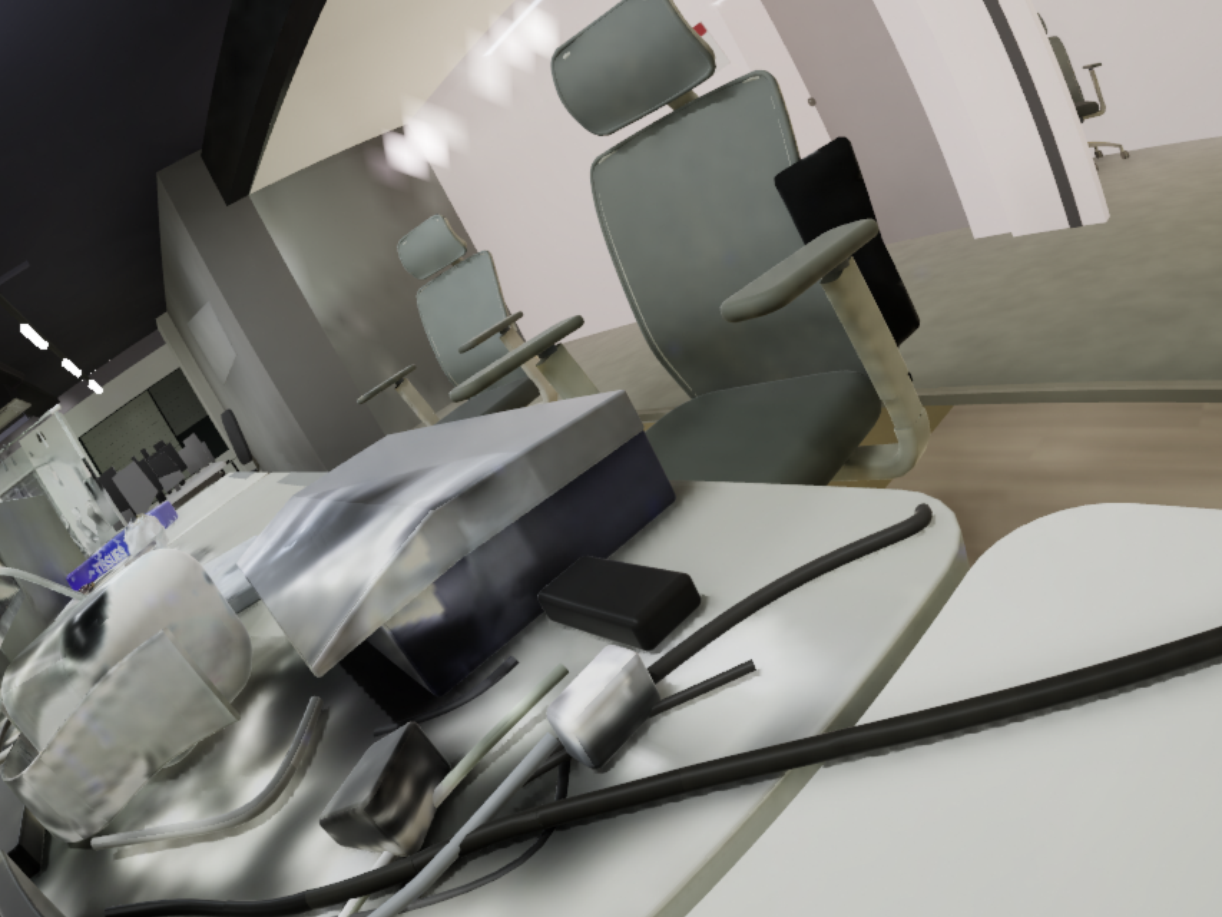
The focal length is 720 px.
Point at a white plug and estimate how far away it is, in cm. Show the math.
Pixel: (589, 725)
Edge pixels: (564, 746), (644, 666)
Apparent size = √((644 - 564)² + (746 - 666)²) = 113 px
True size ≈ 2.8 cm
Depth = focal length · true size / apparent size = 720 · 2.8 / 113 = 17.8 cm
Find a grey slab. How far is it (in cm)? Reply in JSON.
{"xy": [414, 509], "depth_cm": 23.5}
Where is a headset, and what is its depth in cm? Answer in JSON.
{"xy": [169, 666], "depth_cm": 22.8}
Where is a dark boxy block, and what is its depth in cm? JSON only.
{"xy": [396, 762], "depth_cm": 17.4}
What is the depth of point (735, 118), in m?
1.04
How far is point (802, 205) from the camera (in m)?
0.96
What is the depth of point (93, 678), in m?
0.26
